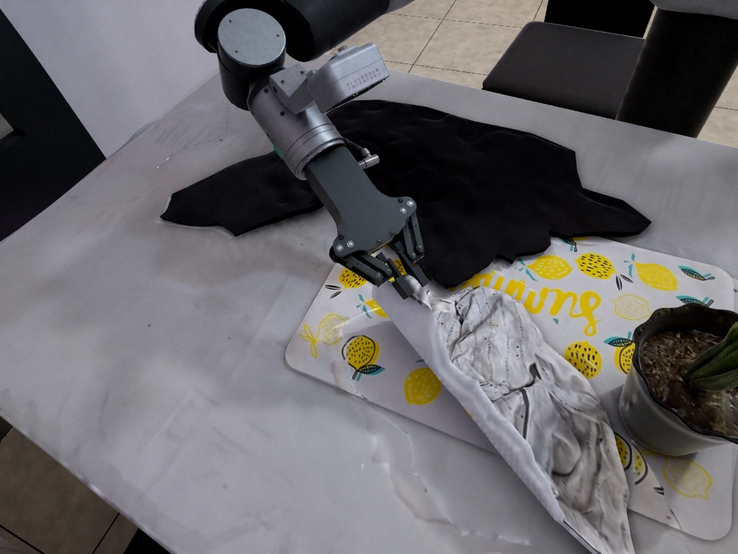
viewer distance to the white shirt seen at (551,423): 44.5 centimeters.
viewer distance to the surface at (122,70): 134.4 centimeters.
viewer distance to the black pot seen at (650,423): 39.3 centimeters.
